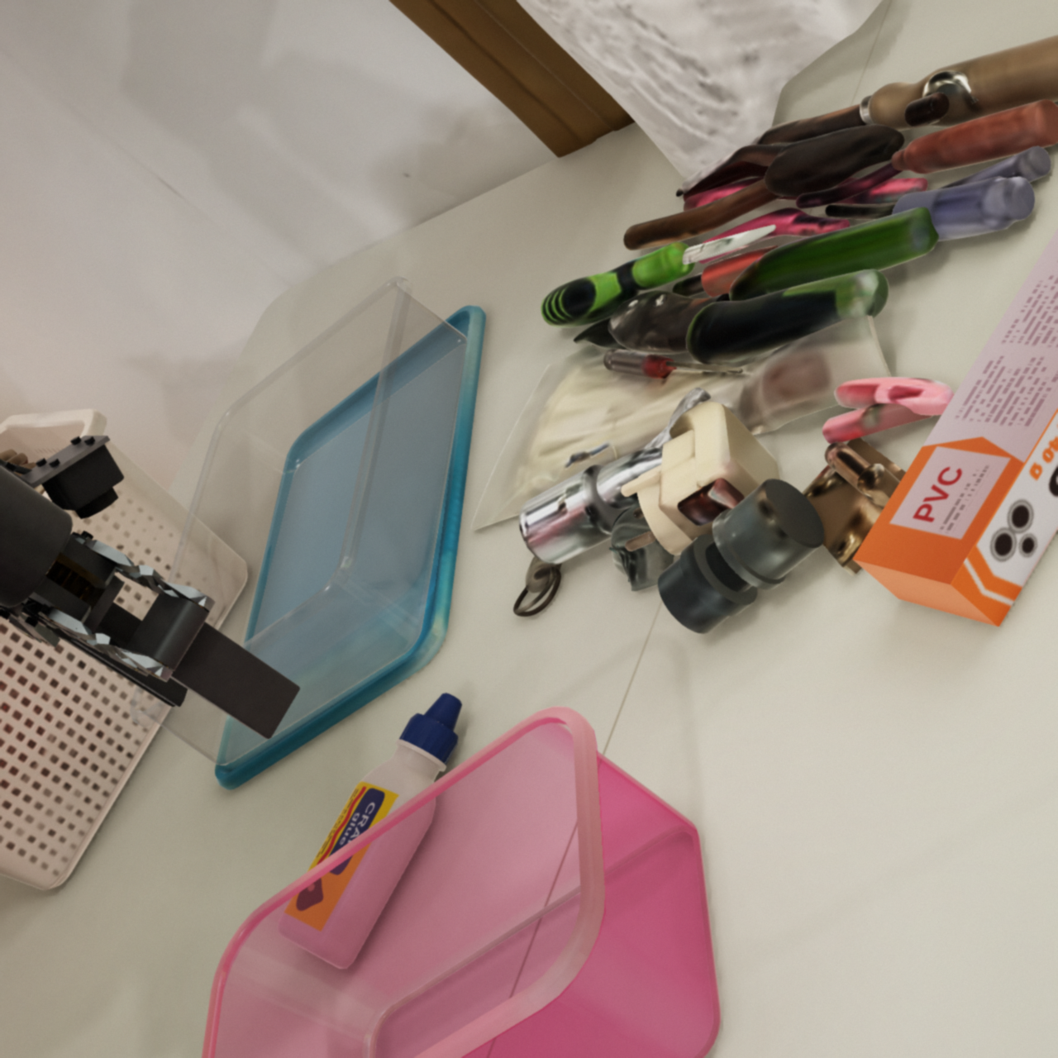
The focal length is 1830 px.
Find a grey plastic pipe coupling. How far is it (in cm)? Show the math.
Location: (699, 602)
Endpoints: (670, 612), (809, 501)
Apparent span = sqrt((809 - 670)**2 + (612 - 501)**2) = 178 px
Actual span ~ 6.6 cm
Depth = focal length * actual span / apparent span = 1830 * 6.6 / 178 = 67.9 cm
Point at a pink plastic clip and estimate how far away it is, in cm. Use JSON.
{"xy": [878, 408], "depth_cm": 67.7}
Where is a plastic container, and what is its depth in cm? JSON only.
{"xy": [332, 551], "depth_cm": 98.4}
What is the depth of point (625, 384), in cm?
84.1
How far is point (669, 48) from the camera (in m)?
0.866
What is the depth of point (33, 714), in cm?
99.3
